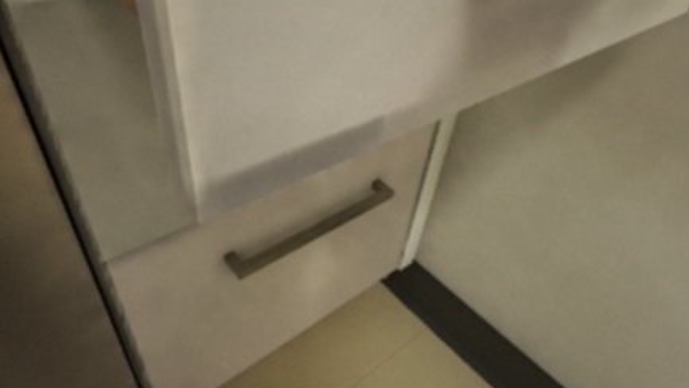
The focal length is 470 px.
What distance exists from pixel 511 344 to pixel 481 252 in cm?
16.9

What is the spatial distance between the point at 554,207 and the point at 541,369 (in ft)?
0.967

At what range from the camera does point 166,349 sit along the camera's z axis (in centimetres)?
55.2

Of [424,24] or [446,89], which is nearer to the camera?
[424,24]

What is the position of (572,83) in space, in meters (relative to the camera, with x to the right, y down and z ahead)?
(0.264, -0.127, 0.531)

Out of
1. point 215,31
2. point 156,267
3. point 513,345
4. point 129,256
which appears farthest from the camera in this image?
point 513,345

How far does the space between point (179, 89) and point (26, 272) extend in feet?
1.103

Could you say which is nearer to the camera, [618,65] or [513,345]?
[618,65]

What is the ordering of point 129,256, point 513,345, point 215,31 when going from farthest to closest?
point 513,345 > point 129,256 > point 215,31

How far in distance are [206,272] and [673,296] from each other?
0.536 meters

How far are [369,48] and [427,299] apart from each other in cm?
80.3

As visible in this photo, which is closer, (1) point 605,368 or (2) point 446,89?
(2) point 446,89

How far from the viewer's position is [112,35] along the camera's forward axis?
12.22 inches

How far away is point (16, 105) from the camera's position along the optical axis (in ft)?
0.987

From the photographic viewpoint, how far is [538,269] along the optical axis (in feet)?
2.193

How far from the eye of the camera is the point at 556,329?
685 millimetres

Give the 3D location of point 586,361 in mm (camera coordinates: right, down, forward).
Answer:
(353, 245, 662)

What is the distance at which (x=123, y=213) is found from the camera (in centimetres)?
39.3

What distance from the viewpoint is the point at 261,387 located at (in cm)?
79.4

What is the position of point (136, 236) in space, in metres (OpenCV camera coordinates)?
(-0.178, 0.037, 0.415)

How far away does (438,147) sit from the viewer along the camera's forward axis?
0.699m

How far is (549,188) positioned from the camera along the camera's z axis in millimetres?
605

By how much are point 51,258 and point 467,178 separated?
1.762 ft
